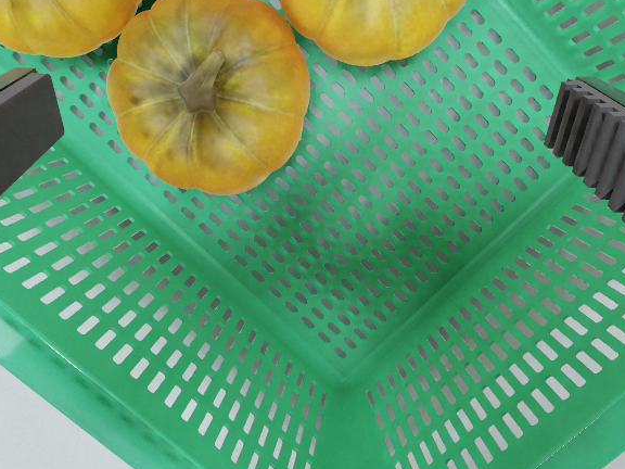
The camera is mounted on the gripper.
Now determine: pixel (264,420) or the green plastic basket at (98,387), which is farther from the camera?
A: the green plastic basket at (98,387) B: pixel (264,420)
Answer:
B
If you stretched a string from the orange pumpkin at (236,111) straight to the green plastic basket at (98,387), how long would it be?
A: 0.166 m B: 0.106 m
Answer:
B
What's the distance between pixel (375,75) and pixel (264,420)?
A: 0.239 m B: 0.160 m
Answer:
B
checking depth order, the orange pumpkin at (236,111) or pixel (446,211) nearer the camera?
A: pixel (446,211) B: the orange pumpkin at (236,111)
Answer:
B
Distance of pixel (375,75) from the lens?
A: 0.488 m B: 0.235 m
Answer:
B
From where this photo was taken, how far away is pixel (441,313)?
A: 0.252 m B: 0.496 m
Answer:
A
